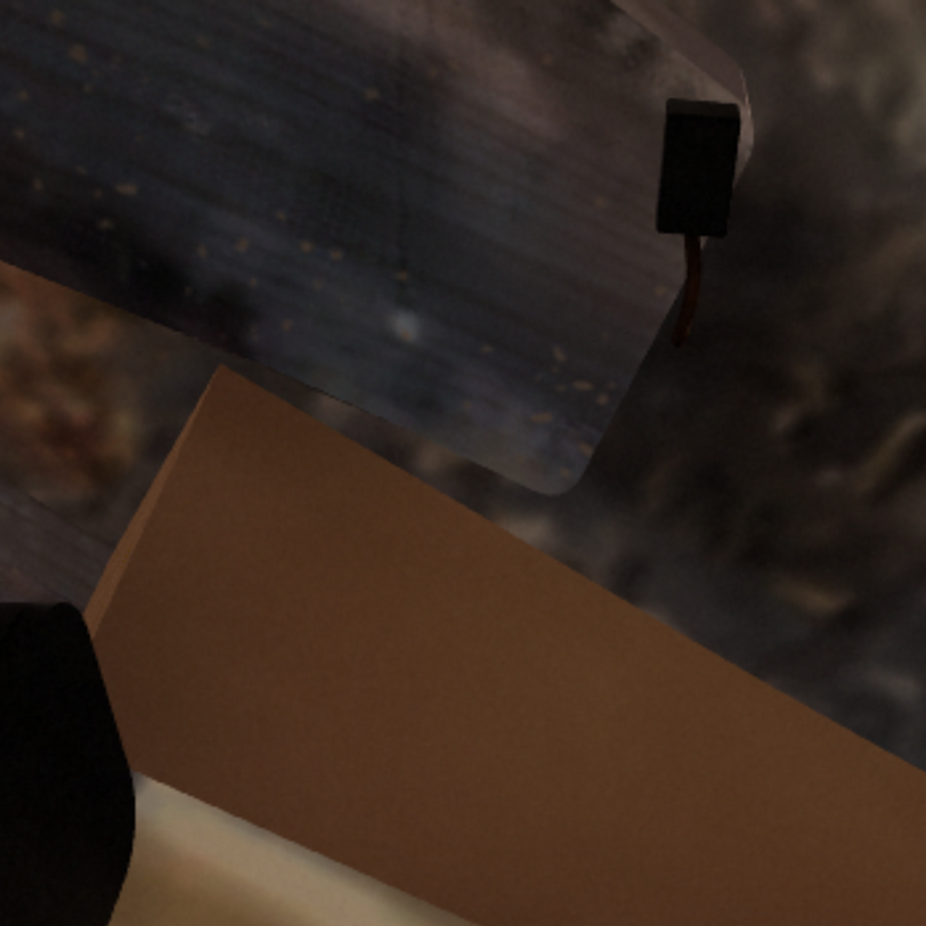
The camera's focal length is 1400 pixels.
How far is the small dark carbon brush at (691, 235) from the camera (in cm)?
16.4
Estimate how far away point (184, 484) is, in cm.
16.6
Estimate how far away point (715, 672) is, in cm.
21.3
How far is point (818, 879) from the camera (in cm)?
19.1
